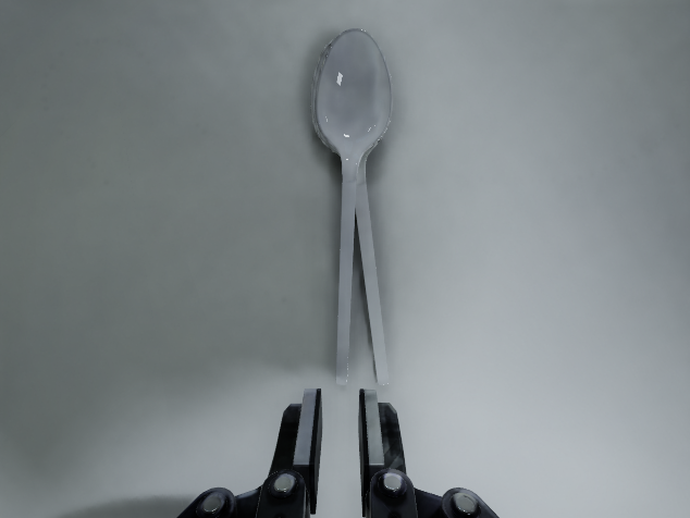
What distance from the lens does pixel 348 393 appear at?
0.18m

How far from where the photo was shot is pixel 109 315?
0.603ft

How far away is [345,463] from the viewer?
0.586ft

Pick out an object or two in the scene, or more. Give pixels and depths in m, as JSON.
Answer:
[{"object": "white spoon", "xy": [349, 70], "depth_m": 0.181}]

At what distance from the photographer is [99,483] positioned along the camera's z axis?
0.582ft

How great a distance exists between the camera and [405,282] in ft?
0.61

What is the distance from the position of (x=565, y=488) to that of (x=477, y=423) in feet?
0.16

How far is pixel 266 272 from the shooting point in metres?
0.19

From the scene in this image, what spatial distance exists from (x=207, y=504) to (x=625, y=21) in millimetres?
277

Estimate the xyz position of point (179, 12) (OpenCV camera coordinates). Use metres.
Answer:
(-0.085, -0.127, 0.196)

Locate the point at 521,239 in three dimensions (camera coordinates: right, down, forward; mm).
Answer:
(87, -9, 188)

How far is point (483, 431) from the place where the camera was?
0.18m

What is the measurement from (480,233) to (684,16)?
15.6 cm

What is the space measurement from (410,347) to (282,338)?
6.2 centimetres

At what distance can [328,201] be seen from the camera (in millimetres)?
189
